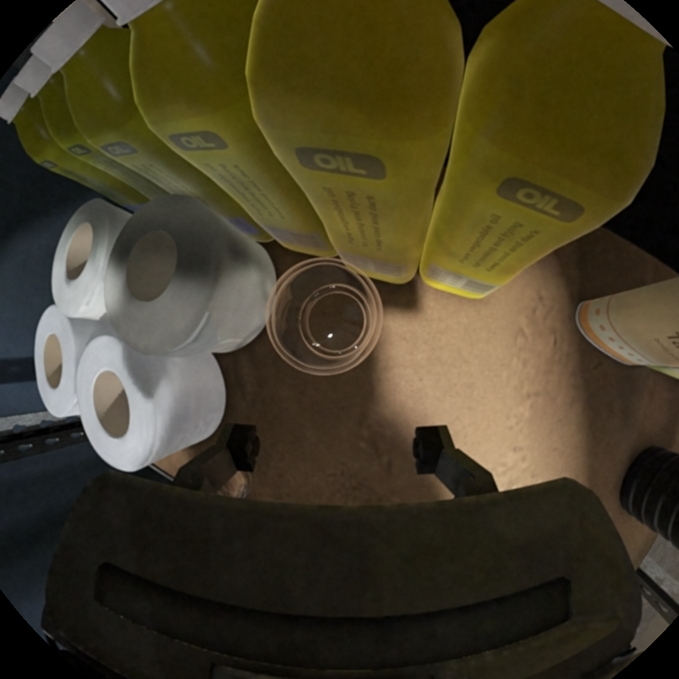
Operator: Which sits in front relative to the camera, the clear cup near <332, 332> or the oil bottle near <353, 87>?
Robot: The oil bottle
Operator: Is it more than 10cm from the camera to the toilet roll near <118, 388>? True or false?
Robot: True
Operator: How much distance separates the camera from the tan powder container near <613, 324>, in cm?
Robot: 15.0cm
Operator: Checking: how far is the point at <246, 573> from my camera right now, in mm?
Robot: 62mm
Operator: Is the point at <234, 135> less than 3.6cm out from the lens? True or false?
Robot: False
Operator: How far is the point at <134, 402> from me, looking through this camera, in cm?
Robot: 16.3cm
